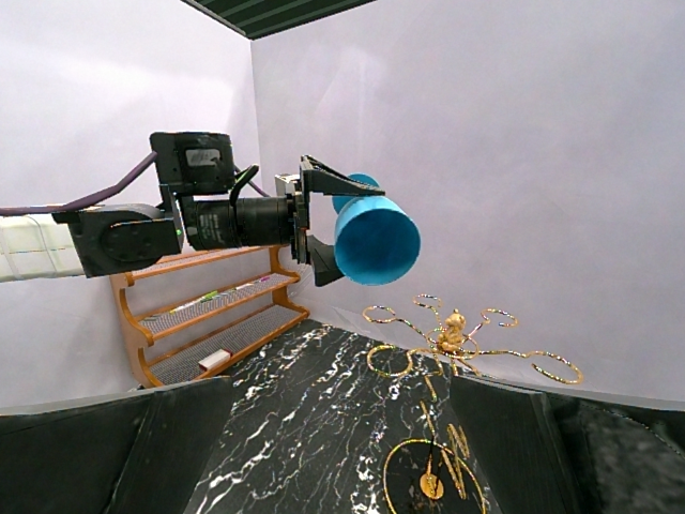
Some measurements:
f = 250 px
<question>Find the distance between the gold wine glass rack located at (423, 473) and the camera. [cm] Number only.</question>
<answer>43.7</answer>
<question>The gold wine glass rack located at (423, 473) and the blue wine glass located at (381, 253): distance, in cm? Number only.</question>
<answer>40.9</answer>
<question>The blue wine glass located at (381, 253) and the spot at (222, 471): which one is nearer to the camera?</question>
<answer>blue wine glass located at (381, 253)</answer>
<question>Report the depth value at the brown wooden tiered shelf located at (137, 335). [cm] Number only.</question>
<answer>57.4</answer>
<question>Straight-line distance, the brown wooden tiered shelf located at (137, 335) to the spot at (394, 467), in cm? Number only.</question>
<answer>59.9</answer>
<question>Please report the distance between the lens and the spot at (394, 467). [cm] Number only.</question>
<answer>44.6</answer>
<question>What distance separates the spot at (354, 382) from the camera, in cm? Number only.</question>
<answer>65.7</answer>
